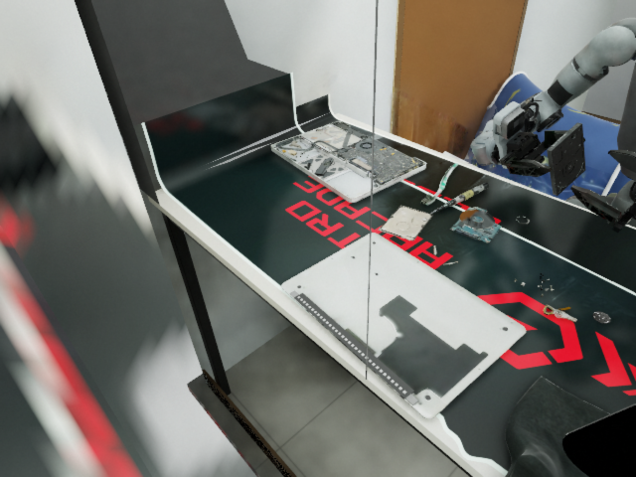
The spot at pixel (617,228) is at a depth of 0.645 m.
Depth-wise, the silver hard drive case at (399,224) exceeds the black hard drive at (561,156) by 0.173 m.
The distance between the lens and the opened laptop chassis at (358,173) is 1.024 m.
